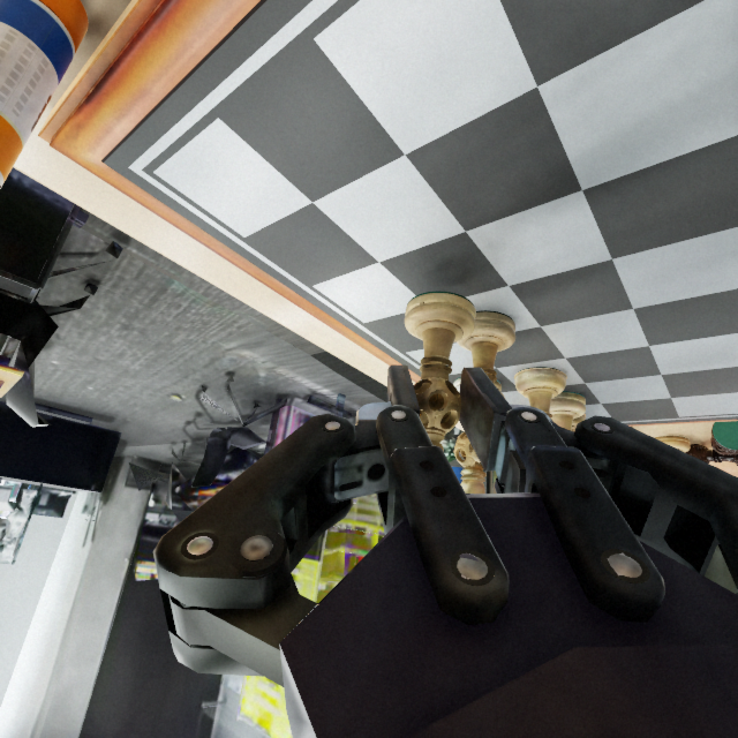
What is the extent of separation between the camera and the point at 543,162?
5.18 inches

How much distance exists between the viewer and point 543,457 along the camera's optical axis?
10.0 centimetres

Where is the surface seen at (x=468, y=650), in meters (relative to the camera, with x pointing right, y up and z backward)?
(0.014, -0.041, -0.065)

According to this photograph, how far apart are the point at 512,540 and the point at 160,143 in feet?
0.500

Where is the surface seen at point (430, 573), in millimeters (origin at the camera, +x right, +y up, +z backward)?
(10, -34, -74)

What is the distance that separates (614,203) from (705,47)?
0.047 metres

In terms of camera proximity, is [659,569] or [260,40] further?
[260,40]

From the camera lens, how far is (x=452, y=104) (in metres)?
0.119

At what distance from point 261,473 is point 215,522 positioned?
0.054ft

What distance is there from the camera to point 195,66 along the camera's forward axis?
0.119m

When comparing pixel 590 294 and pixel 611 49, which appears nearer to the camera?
pixel 611 49

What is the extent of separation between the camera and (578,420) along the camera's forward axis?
1.032 ft

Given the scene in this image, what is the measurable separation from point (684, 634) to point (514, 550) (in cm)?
2.7

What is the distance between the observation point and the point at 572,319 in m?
0.209

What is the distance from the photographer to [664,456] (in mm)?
110

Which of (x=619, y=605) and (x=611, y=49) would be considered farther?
(x=611, y=49)

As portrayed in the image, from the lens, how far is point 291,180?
0.151 meters
